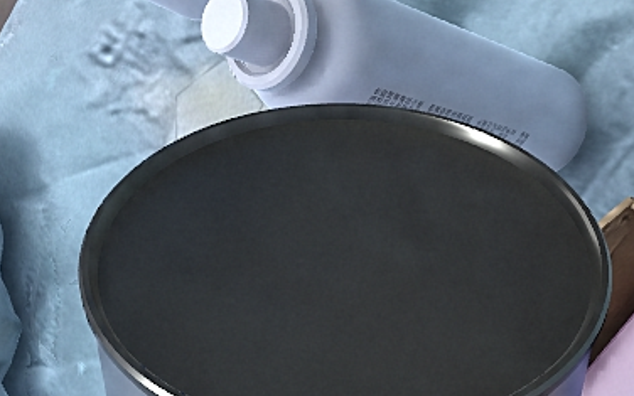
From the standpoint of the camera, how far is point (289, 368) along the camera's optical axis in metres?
0.149

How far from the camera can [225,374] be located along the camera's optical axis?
14.8 cm

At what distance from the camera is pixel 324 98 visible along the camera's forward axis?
0.301 metres

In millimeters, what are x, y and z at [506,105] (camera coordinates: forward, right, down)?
(357, 64, -31)

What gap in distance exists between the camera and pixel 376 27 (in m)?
0.303

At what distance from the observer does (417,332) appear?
15.5cm

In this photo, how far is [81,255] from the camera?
6.54 inches

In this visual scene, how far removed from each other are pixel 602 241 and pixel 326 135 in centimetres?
5.6

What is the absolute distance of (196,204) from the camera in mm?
180

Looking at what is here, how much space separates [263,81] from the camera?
296 mm

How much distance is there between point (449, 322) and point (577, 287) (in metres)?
0.022

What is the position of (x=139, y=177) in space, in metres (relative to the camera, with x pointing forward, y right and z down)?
(0.184, -0.031, -0.004)

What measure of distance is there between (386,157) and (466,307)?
4.2 cm

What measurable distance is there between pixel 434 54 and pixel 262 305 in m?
0.181

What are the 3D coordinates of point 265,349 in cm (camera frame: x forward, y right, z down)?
(15.2, -0.7, 2.2)

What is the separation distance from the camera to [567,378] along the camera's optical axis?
0.147 metres
